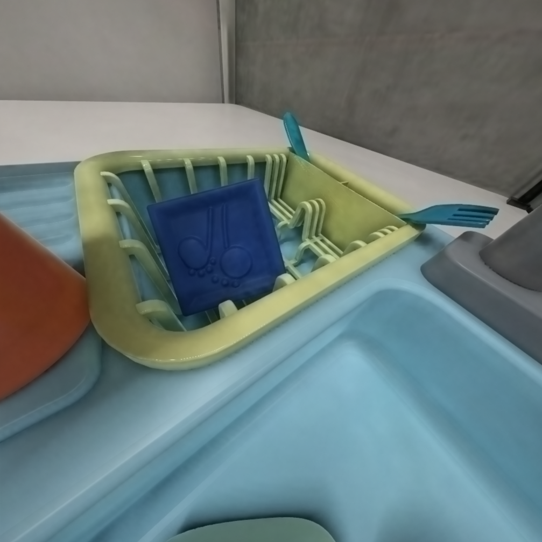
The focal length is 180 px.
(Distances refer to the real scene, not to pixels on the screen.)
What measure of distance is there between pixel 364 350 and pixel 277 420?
6.9 centimetres

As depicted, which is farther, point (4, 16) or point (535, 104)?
point (535, 104)

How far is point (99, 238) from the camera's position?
0.211ft

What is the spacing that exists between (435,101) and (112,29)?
966 mm

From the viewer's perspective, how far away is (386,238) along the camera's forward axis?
95 mm

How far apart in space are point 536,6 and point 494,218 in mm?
468

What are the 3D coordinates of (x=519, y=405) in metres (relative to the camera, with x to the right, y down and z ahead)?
(0.100, 0.054, 0.071)

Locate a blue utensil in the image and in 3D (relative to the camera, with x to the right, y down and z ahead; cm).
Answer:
(291, 128), at (2.0, -13.1, 16.3)

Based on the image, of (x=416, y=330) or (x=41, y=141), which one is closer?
(x=416, y=330)

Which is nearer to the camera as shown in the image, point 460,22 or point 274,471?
point 274,471

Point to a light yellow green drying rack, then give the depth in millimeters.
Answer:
(311, 193), 161 millimeters

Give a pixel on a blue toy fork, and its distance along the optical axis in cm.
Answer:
(426, 215), 10.6 cm

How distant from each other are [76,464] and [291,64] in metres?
1.076

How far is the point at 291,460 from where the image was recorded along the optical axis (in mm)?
82

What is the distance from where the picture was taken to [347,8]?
539 millimetres

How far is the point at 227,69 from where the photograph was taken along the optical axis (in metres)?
0.799

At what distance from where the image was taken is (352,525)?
0.073 metres

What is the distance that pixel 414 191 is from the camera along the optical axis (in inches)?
17.96

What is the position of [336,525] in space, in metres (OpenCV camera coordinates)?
(0.027, 0.103, 0.073)

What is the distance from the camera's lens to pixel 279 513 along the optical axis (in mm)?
72
